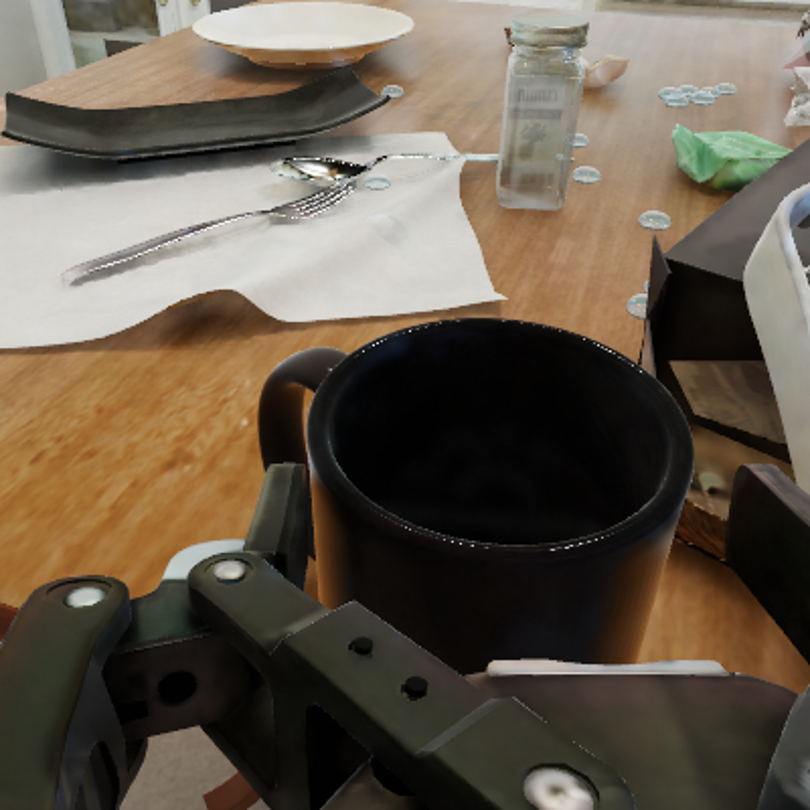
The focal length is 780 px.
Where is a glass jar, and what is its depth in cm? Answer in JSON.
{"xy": [537, 77], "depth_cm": 44.1}
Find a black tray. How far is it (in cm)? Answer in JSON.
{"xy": [154, 138], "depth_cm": 56.1}
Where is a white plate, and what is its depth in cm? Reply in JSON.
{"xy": [276, 33], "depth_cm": 83.6}
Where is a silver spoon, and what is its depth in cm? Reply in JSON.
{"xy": [298, 171], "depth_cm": 51.5}
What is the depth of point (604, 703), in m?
0.090
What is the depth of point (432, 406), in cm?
20.8
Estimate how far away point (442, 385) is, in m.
0.205
